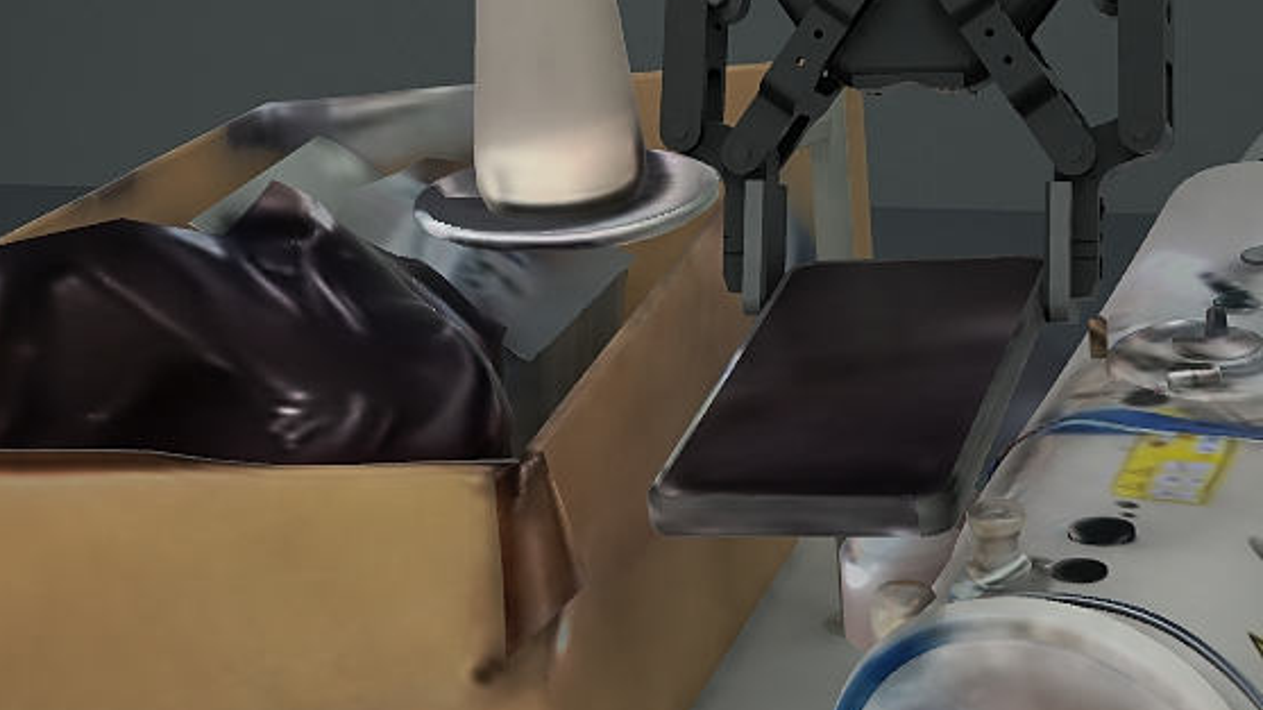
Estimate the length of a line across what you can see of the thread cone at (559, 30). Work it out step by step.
True size ~ 5.5 cm
Opposite edges: (476, 30), (621, 30)
Size in pixels = 621 - 476 = 145 px
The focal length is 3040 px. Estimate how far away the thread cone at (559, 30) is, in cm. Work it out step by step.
Distance from the camera = focal length * true size / size in pixels = 3040 * 5.5 / 145 = 115.3 cm
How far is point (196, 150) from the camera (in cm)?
157.4
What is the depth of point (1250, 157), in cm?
119.1
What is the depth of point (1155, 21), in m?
0.81
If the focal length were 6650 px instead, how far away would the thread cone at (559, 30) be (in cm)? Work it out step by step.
Distance from the camera = focal length * true size / size in pixels = 6650 * 5.5 / 145 = 252.2 cm
